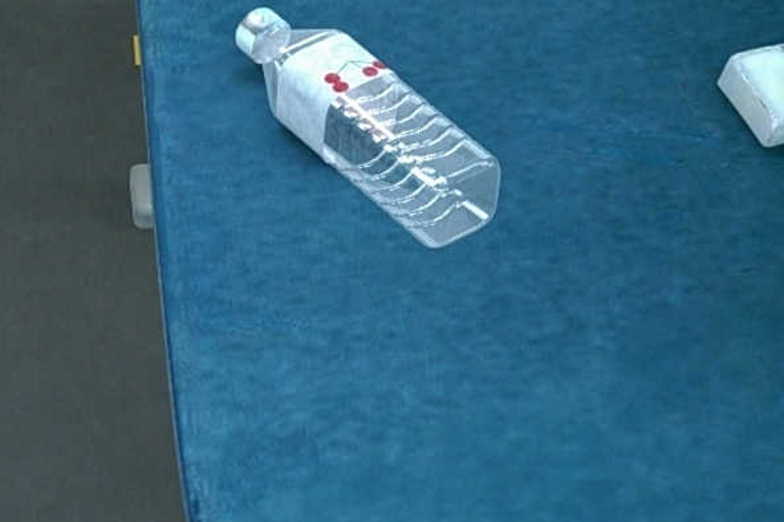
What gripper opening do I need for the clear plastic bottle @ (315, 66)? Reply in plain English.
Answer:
The width across the clear plastic bottle @ (315, 66) works out to 0.2 feet.
